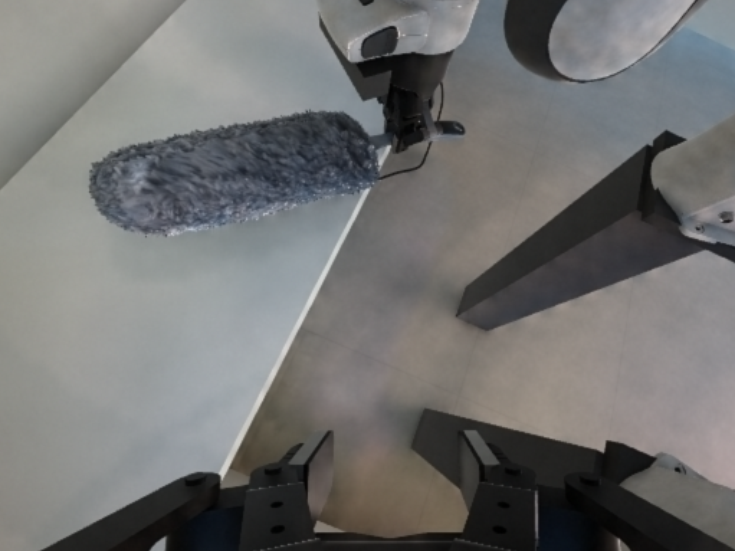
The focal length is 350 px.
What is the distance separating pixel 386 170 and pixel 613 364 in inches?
49.80

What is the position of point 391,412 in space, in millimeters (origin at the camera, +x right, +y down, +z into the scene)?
(96, 485, 1260)

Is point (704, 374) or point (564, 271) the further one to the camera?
point (704, 374)

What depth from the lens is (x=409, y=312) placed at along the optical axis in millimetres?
1371

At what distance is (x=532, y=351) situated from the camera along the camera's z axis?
1358mm

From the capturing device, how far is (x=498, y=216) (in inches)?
60.21

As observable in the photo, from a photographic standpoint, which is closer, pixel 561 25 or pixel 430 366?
pixel 561 25

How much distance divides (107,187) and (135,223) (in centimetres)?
3.8

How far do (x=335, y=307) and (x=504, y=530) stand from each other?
4.286ft

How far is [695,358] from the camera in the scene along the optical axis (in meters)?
1.396

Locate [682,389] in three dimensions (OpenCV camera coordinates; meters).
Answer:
(1.324, 0.474, 1.353)

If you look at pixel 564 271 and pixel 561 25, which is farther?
pixel 564 271

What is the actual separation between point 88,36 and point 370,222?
105.8 cm

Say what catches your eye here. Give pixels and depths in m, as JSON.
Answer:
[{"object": "grey duster", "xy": [304, 154], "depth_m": 0.393}]

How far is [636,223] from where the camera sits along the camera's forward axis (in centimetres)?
53.2

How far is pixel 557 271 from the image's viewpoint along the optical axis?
2.490ft

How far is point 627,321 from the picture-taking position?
4.674ft

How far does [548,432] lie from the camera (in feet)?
4.172
